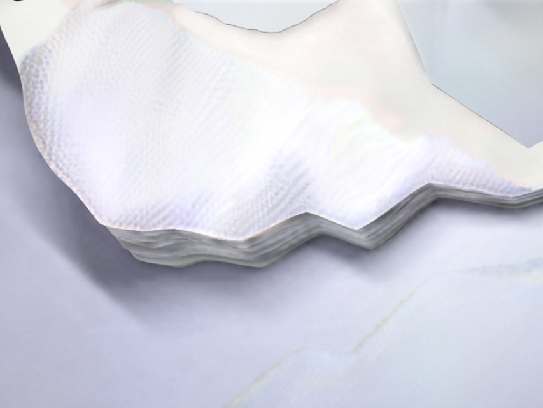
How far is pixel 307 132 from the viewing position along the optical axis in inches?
85.97

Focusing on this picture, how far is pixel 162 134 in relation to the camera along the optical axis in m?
2.195

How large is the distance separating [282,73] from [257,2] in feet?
0.243

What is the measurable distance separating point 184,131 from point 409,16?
0.247 meters

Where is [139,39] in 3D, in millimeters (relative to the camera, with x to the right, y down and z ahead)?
(-131, -162, 2209)

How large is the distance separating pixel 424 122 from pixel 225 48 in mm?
209

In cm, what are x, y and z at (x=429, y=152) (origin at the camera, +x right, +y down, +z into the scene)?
(15.4, -5.0, 217.4)

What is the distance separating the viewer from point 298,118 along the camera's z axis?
7.167 ft

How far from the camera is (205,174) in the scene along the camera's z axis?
2.184m

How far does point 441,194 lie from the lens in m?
2.193

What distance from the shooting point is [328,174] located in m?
2.177

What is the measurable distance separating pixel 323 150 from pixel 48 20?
0.309 m

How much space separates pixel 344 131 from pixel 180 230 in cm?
18.8

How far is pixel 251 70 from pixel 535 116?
281 mm

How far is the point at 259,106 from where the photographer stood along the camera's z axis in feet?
7.184

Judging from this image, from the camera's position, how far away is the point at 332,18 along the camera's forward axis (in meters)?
2.205

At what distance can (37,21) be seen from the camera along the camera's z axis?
224.5 centimetres

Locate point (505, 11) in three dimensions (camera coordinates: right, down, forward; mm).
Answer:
(229, -188, 2195)
